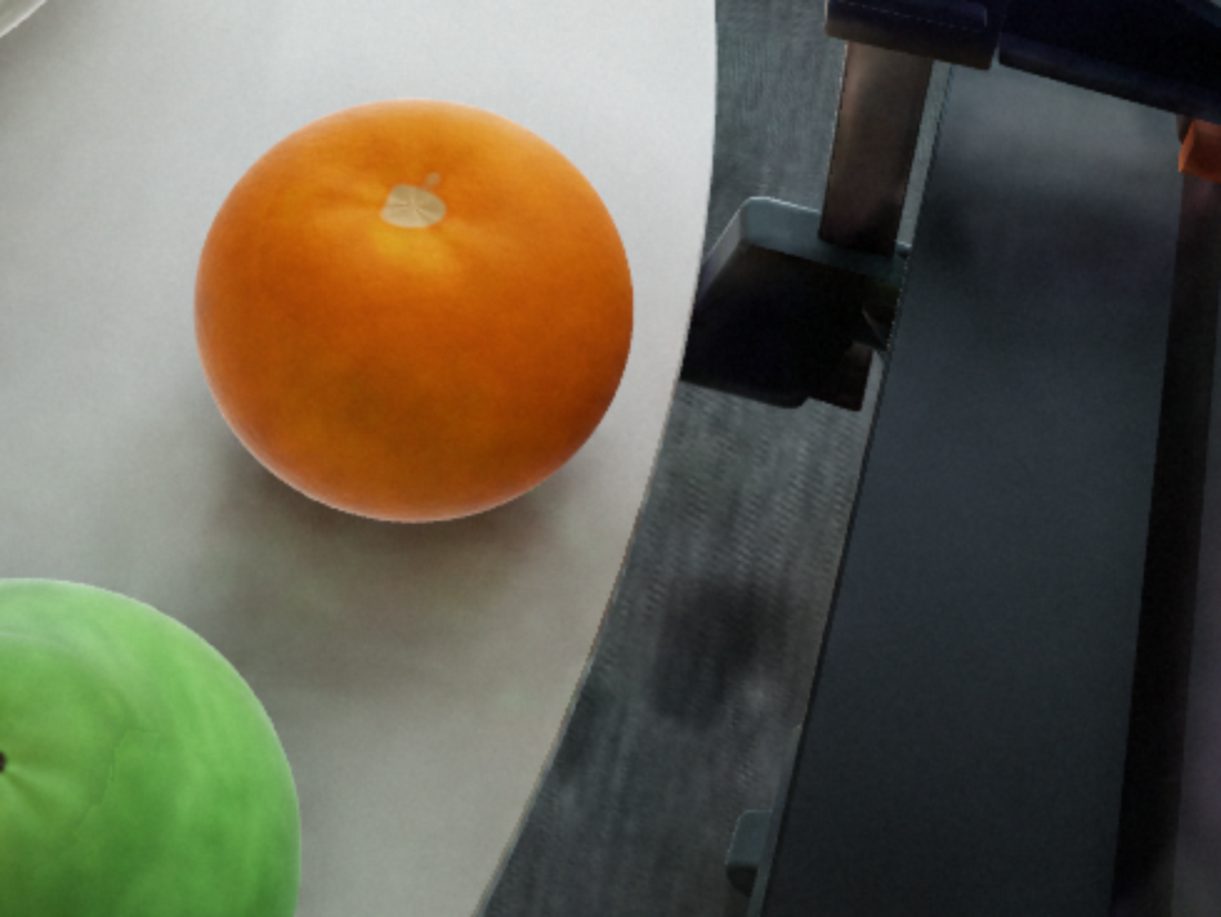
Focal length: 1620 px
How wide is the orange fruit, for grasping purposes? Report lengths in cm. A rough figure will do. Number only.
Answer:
7
